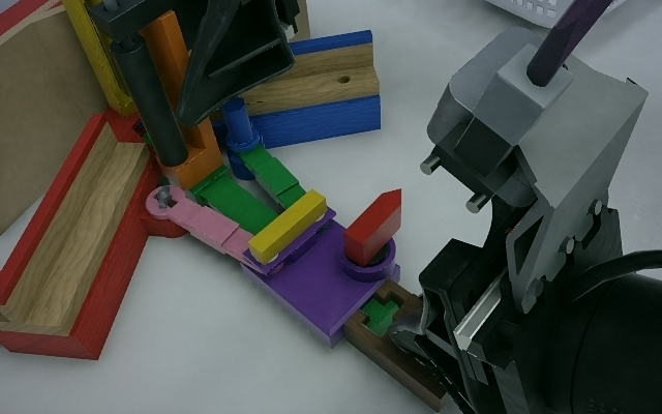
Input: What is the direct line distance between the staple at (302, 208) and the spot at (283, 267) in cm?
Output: 3.8 centimetres
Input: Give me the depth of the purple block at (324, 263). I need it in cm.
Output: 34.0 centimetres
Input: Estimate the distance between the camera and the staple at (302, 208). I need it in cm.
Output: 33.8 centimetres
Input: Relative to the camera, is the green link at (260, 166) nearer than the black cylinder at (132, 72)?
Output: No
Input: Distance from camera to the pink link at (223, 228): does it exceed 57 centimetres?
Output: No
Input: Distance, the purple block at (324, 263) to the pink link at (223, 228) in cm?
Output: 6.8 centimetres
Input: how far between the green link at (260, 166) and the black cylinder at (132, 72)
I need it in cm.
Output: 10.5 centimetres
